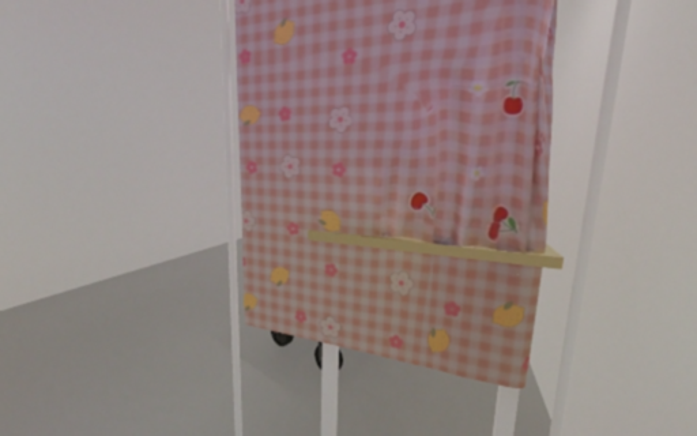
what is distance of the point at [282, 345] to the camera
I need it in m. I'd say 1.53 m.
